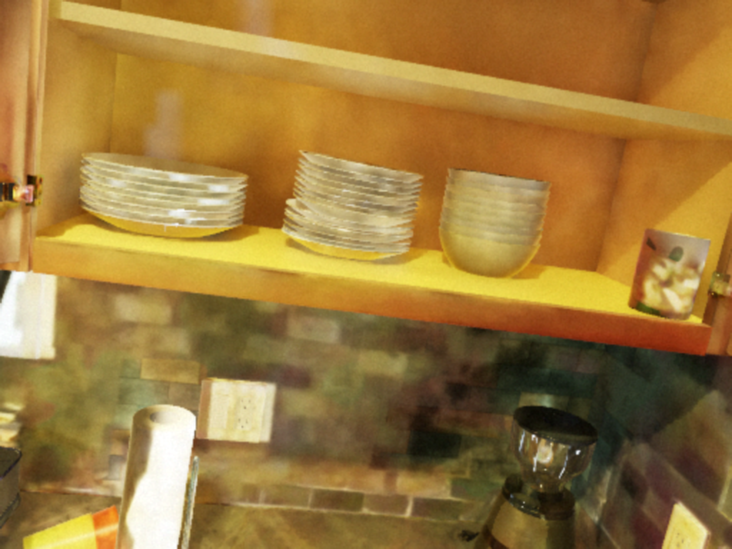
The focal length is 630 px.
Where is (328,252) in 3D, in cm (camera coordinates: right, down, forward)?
(-5.4, -3.2, 89.1)

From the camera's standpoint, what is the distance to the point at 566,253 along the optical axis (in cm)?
115.0

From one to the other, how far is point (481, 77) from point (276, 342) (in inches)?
23.61

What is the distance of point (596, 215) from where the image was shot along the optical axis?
114.1 cm

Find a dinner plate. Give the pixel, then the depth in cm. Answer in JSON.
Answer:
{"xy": [165, 205], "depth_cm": 80.6}

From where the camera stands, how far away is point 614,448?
44.47 inches

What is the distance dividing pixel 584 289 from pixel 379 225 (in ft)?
1.09

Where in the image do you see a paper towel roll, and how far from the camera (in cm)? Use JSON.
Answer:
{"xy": [140, 513], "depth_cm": 87.6}

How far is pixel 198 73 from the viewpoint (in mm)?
1014

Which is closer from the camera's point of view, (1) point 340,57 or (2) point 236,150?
(1) point 340,57

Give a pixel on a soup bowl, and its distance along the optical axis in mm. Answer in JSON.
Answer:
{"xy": [518, 213], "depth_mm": 882}

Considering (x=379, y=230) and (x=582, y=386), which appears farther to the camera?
(x=582, y=386)

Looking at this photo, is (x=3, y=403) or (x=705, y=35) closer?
(x=705, y=35)

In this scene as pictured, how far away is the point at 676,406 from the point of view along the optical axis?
97.2 cm

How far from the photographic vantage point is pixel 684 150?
0.95 m

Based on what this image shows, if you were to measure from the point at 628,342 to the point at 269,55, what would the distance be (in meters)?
0.56

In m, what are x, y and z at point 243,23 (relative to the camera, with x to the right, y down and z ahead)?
(-0.197, -0.404, 1.006)

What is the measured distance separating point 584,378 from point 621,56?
0.59 metres

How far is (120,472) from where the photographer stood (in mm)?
1144

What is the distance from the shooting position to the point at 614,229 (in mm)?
1121

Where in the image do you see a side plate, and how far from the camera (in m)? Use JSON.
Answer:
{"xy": [338, 185], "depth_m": 0.852}
